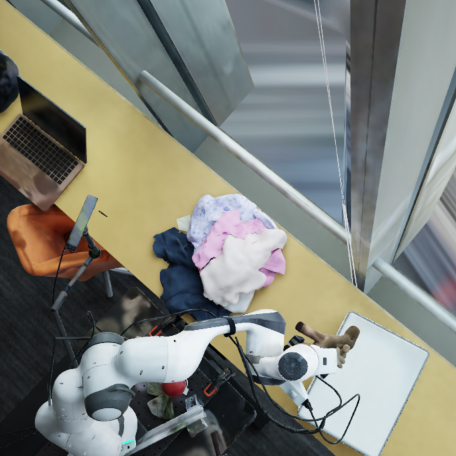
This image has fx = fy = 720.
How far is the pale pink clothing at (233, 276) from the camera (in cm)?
236.6
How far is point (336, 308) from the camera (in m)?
2.385
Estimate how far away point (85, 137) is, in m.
2.477
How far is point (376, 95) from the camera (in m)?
0.848
